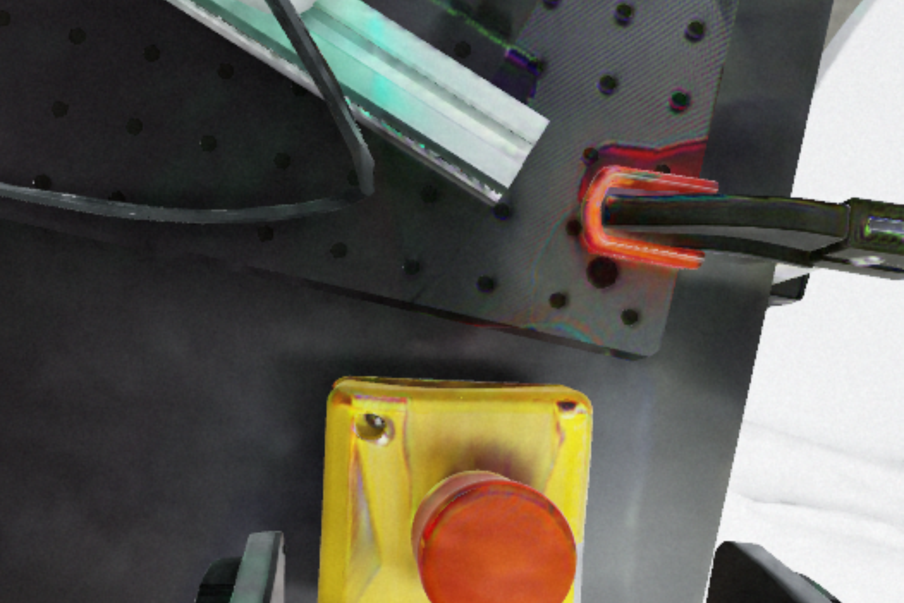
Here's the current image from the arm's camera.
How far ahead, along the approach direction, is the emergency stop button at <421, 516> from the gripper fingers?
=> 3.8 centimeters more.
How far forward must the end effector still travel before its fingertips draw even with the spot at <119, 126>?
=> Around 13.0 centimeters to go.
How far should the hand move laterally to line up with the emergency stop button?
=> 0.9 centimeters to the left to line up with the emergency stop button.
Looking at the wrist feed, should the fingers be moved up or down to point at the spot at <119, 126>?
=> Up from the camera's view.
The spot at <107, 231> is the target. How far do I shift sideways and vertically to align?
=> It needs 10.7 centimeters to the left and 6.1 centimeters up.
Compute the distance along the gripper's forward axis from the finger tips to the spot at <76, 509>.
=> The spot at <76, 509>: 10.6 centimeters.
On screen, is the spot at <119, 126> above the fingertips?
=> Yes.
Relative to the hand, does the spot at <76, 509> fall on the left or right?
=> Should be left.
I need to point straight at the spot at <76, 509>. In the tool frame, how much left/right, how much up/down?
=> The in-plane displacement from the gripper axis to the spot at <76, 509> amounts to 12.2 centimeters to the left and 3.4 centimeters down.
